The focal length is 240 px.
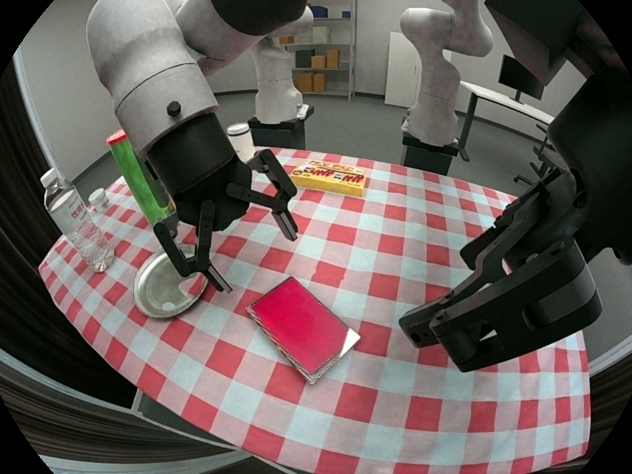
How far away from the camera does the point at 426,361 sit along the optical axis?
0.798 feet

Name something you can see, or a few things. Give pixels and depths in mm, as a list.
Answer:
- clear water bottle [65, 204]: 227 mm
- silver plate [150, 294]: 309 mm
- yellow food box [318, 170]: 486 mm

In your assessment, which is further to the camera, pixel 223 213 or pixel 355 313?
pixel 355 313

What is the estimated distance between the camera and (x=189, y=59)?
0.146 m

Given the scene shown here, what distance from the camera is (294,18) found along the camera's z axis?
154 millimetres

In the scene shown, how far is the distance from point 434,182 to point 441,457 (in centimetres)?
51.5

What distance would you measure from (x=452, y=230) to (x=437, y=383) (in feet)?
0.887

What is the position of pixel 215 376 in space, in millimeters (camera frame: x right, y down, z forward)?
(-118, 163, 236)

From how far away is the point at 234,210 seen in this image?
0.731ft

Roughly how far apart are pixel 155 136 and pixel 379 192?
1.347 feet

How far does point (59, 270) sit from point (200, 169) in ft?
1.696

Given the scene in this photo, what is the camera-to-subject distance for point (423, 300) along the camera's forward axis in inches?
11.78

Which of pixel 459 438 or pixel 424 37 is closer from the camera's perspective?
pixel 459 438

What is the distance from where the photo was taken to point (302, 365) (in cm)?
23.8

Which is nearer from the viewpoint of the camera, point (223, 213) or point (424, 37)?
point (223, 213)

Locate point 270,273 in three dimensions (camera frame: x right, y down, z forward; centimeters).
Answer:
(-6.6, 5.2, 34.2)

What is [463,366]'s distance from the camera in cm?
6.8

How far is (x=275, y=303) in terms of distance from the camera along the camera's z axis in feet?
0.960
